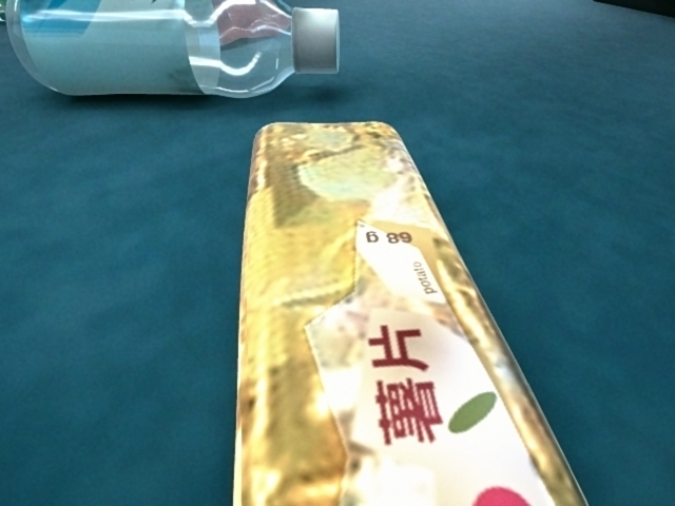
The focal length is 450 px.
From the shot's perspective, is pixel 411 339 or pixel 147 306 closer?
pixel 411 339

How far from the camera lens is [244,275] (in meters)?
0.106

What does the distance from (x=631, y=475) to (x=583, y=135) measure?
0.577ft

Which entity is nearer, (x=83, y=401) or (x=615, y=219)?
(x=83, y=401)

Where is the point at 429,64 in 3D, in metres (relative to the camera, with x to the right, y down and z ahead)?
(0.061, -0.124, 0.296)

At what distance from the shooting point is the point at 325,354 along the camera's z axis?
0.085m

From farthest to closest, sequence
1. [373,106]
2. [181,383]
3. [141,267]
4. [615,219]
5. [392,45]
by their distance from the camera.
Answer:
1. [392,45]
2. [373,106]
3. [615,219]
4. [141,267]
5. [181,383]

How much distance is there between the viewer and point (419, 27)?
0.360 meters

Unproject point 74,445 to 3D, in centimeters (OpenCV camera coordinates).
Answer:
(-5.9, 4.3, 10.4)

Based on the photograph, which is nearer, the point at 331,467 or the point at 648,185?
the point at 331,467

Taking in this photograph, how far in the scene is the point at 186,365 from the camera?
120 millimetres

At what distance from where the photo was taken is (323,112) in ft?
0.782

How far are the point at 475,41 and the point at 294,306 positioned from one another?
12.49 inches

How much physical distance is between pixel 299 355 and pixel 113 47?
0.198 m

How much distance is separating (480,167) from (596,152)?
62 millimetres

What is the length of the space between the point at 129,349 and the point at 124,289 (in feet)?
0.079

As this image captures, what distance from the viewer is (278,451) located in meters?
0.071

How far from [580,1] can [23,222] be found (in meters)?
0.512

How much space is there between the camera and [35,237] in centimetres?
15.8

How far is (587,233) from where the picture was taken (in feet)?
0.538

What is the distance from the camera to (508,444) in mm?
72

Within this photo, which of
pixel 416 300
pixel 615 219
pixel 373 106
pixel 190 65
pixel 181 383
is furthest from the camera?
pixel 373 106

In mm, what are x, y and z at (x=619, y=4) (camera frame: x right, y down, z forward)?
(276, -243, 432)
